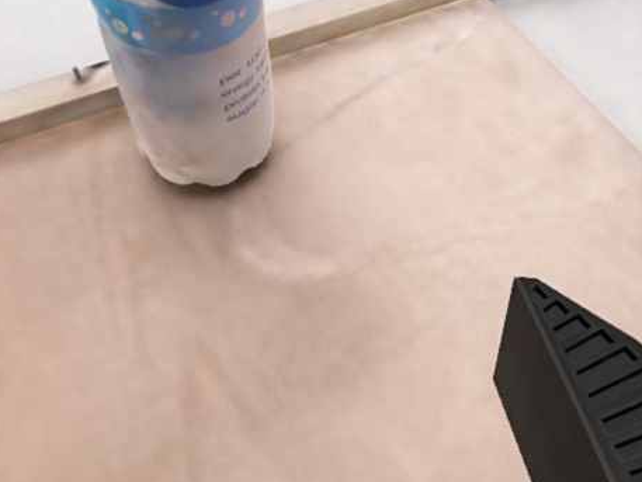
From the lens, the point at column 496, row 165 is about 29.6 cm away.
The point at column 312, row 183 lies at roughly 29.0 cm from the camera.
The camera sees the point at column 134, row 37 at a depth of 20.9 cm.
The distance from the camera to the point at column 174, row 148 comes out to 25.6 cm.
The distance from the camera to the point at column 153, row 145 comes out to 26.0 cm.
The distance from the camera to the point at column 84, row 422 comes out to 23.2 cm.
